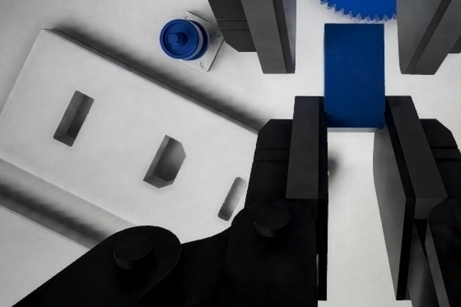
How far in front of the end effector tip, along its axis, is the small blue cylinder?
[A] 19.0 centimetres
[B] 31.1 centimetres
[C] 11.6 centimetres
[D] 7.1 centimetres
[D] 7.1 centimetres
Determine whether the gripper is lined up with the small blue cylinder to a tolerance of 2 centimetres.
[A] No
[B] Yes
[A] No
